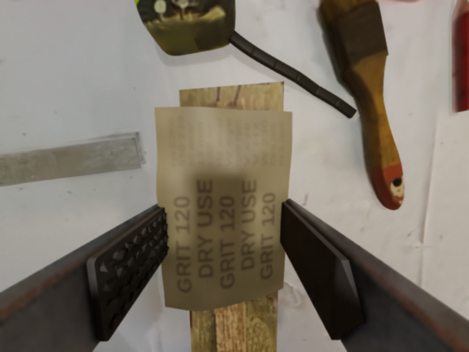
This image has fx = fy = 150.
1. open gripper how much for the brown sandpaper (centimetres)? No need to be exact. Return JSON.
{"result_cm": 6}
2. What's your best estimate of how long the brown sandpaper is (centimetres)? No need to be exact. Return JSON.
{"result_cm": 10}
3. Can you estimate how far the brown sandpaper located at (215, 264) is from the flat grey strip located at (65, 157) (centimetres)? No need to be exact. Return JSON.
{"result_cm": 16}
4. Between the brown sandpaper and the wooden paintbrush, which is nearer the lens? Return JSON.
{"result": "brown sandpaper"}
